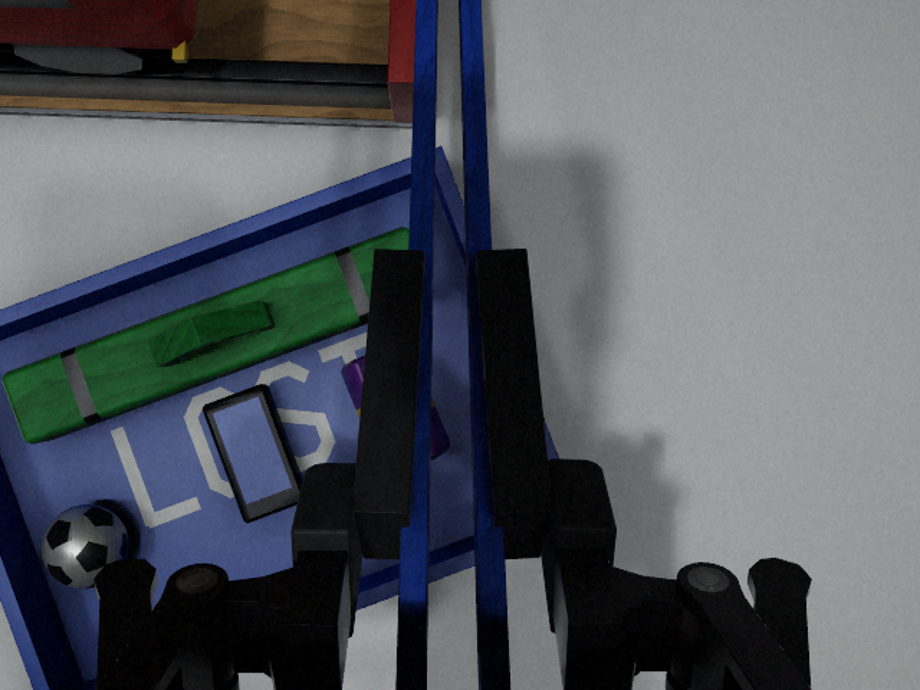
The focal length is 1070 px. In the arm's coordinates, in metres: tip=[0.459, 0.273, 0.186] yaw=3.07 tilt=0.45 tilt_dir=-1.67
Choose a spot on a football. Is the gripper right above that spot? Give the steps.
Football: at (91, 546)
Going straight down, the gripper lands at: (443, 452)
Error right in the picture ≈ -0.090 m
Error up in the picture ≈ -0.022 m
Picture right, in the arm's axes = (cos(yaw), sin(yaw)) = (cos(3.07), sin(3.07)) = (-0.997, 0.072)
Picture up, in the arm's axes = (-sin(yaw), cos(yaw)) = (-0.072, -0.997)
Move = error right × picture right + error up × picture up = -0.090 × (-0.997, 0.072) + (-0.022) × (-0.072, -0.997) = (0.091, 0.015) m
Target = tip + move = (0.459, 0.273) + (0.091, 0.015) = (0.550, 0.288) m
Distance to move = √(0.091² + 0.015²) = 0.092 m
Lined up (within 0.02 m)? 0.092 ≥ 0.02, so no
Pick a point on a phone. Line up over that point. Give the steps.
Phone: at (252, 449)
Going straight down, the gripper lands at: (443, 452)
Error right in the picture ≈ -0.051 m
Error up in the picture ≈ 0.001 m
Picture right, in the arm's axes = (cos(yaw), sin(yaw)) = (cos(3.07), sin(3.07)) = (-0.997, 0.072)
Picture up, in the arm's axes = (-sin(yaw), cos(yaw)) = (-0.072, -0.997)
Move = error right × picture right + error up × picture up = -0.051 × (-0.997, 0.072) + 0.001 × (-0.072, -0.997) = (0.051, -0.005) m
Target = tip + move = (0.459, 0.273) + (0.051, -0.005) = (0.510, 0.268) m
Distance to move = √(0.051² + (-0.005)²) = 0.051 m
Already lined up (within 0.02 m)? 0.051 ≥ 0.02, so no
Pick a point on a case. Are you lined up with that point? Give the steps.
Case: at (157, 350)
Going straight down, the gripper lands at: (443, 452)
Error right in the picture ≈ -0.071 m
Error up in the picture ≈ 0.028 m
Picture right, in the arm's axes = (cos(yaw), sin(yaw)) = (cos(3.07), sin(3.07)) = (-0.997, 0.072)
Picture up, in the arm's axes = (-sin(yaw), cos(yaw)) = (-0.072, -0.997)
Move = error right × picture right + error up × picture up = -0.071 × (-0.997, 0.072) + 0.028 × (-0.072, -0.997) = (0.069, -0.033) m
Target = tip + move = (0.459, 0.273) + (0.069, -0.033) = (0.528, 0.240) m
Distance to move = √(0.069² + (-0.033)²) = 0.076 m
Lined up (within 0.02 m)? 0.076 ≥ 0.02, so no
